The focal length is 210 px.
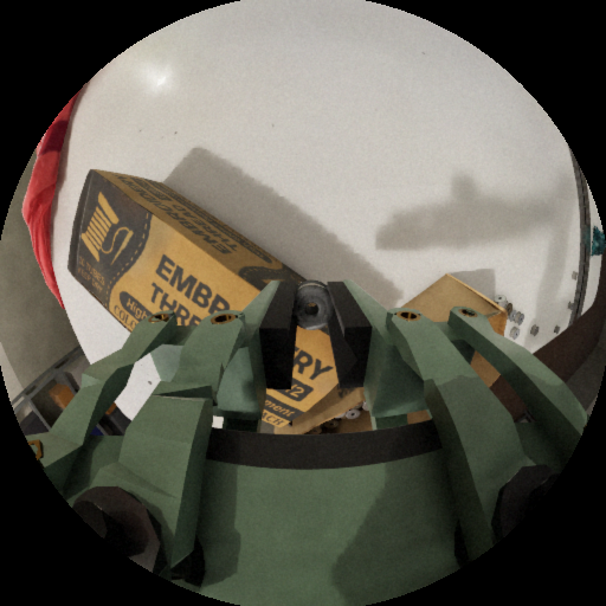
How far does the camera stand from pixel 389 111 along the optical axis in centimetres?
15.9

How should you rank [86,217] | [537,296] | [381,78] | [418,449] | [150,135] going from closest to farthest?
[418,449], [86,217], [381,78], [150,135], [537,296]

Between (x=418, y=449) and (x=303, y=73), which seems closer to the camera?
(x=418, y=449)

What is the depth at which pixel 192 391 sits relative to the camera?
24mm

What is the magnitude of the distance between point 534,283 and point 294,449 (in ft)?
1.536

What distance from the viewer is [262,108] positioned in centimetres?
16.2

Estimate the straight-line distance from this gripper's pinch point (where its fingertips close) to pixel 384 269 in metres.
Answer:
0.153

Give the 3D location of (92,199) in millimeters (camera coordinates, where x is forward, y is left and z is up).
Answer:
(100, 176, 87)

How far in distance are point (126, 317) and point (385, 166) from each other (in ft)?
0.968

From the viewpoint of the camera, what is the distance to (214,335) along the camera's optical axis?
0.127 feet

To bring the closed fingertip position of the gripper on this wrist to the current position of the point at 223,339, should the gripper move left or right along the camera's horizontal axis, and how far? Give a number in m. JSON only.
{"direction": "left", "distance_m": 0.020}

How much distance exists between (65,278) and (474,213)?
691 mm

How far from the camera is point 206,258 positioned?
12.1cm

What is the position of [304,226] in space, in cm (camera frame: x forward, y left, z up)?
(21.0, -0.2, 7.9)

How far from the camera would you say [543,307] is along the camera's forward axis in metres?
0.234

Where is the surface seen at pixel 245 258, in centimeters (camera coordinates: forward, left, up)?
(16.3, 4.6, 3.5)

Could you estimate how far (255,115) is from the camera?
165 millimetres

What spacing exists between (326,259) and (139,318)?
0.623 feet

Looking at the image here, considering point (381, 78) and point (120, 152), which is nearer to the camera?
point (381, 78)

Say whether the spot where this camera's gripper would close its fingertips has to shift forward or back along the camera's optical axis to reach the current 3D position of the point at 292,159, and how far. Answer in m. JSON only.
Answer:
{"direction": "forward", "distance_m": 0.083}

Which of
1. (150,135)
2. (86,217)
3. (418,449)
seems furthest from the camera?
(150,135)

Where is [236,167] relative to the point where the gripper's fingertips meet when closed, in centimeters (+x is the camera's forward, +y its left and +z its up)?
(8.5, 7.6, 14.5)

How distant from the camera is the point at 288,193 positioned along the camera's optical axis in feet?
0.650

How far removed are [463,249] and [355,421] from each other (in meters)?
0.283

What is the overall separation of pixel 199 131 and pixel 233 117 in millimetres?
43

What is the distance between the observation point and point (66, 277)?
22.7 cm

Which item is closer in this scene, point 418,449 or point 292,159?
point 418,449
